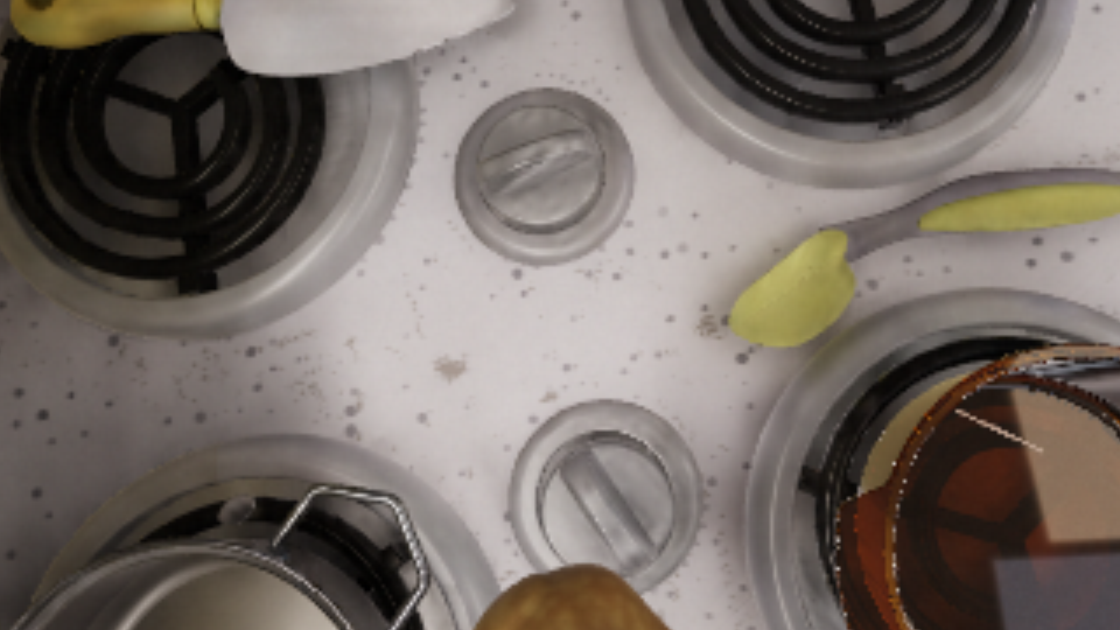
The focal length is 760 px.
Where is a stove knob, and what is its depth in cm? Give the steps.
Pixel: (614, 516)
Opposite edges: (542, 490), (675, 521)
Size in pixels = sqrt((675 - 542)^2 + (521 - 490)^2) = 137 px
Real size ≈ 3.6 cm
Depth = focal length * real size / size in pixels = 760 * 3.6 / 137 = 20.0 cm
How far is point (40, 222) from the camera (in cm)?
21.5
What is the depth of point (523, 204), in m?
0.22
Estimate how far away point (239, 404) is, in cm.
22.3
